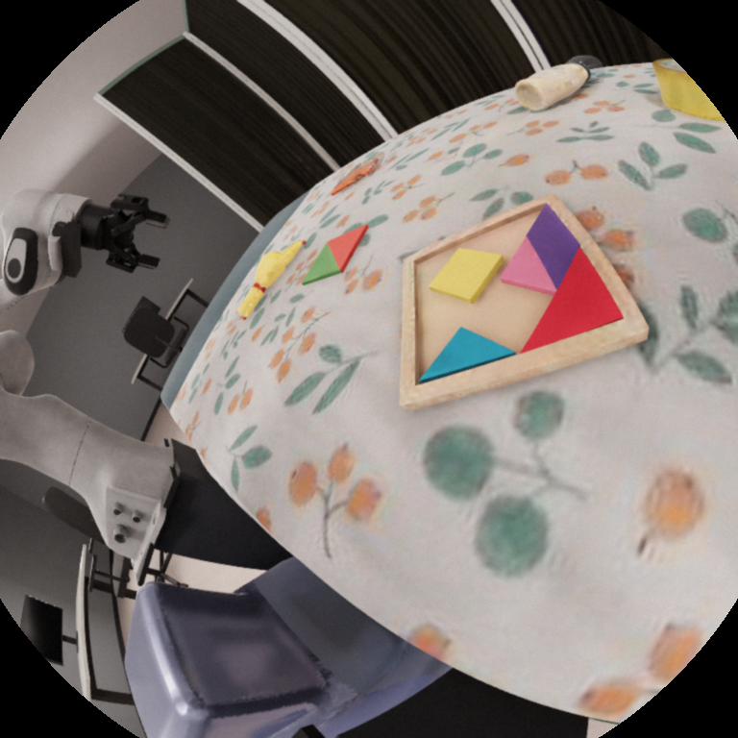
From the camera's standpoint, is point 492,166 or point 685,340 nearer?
point 685,340

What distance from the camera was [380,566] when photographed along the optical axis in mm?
113

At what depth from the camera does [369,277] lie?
24.3 centimetres

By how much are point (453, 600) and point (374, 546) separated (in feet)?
0.148

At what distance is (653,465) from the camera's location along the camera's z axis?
65 mm

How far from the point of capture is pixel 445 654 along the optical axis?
0.074 meters

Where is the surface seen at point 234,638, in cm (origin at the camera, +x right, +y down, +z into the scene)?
(-14.6, 29.3, 20.8)

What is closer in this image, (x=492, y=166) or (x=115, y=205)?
(x=492, y=166)

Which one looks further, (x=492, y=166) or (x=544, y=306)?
(x=492, y=166)

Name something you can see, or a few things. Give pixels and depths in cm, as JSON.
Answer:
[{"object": "yellow rubber chicken", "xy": [276, 264], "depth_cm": 40.7}, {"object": "beige cylinder", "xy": [541, 82], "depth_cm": 18.6}]

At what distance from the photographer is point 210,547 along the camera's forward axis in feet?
1.192

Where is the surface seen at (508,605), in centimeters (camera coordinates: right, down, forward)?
(4.9, 8.3, 7.4)

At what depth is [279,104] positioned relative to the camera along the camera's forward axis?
92.5cm

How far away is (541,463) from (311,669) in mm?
339

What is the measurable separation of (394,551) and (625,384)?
0.117m

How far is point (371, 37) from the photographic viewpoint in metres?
0.463

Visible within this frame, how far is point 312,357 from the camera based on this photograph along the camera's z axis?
0.235 m

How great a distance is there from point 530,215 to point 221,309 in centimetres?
63.8
